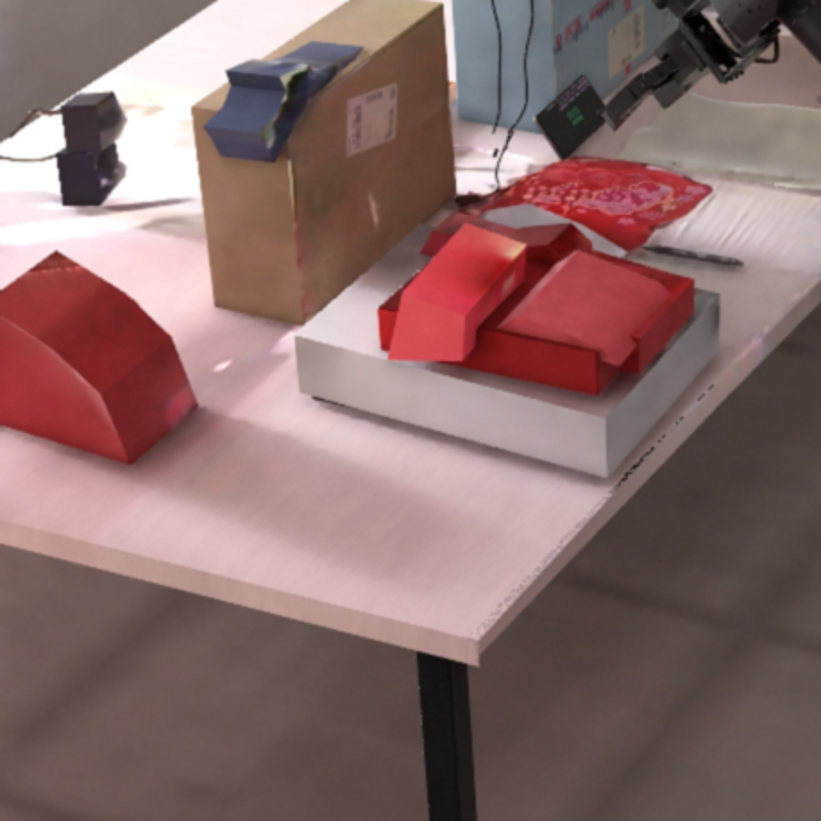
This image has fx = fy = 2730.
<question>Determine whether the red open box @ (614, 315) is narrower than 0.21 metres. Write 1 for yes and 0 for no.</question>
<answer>0</answer>
